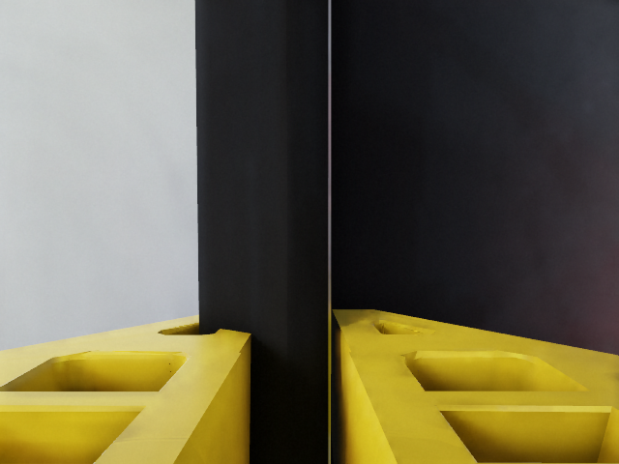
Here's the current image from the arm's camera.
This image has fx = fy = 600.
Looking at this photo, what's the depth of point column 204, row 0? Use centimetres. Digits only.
5.8
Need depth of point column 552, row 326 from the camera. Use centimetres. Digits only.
13.7
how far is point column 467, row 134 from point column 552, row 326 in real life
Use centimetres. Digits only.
5.5
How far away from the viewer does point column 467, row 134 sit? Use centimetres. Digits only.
11.0
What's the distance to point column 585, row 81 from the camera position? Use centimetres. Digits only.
14.4
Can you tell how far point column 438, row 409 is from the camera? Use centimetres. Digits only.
3.7
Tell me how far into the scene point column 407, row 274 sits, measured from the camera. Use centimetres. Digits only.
9.9
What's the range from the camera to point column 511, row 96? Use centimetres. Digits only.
12.0
